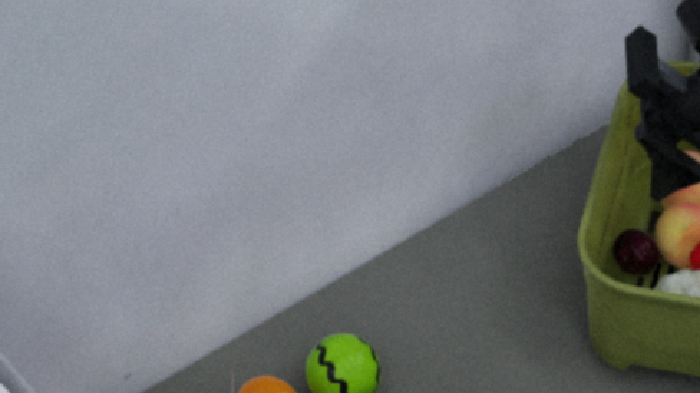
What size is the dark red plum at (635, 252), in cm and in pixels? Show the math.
True size ≈ 6.0 cm
Endpoints: (618, 235), (653, 270)
Apparent size = √((653 - 618)² + (270 - 235)²) = 49 px
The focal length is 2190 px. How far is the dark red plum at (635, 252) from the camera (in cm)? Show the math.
Distance from the camera = focal length × true size / apparent size = 2190 × 6.0 / 49 = 268.2 cm
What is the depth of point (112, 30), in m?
2.16
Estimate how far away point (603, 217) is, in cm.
260.0
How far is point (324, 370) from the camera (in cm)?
245.7
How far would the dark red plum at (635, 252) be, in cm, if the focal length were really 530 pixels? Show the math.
Distance from the camera = focal length × true size / apparent size = 530 × 6.0 / 49 = 64.9 cm
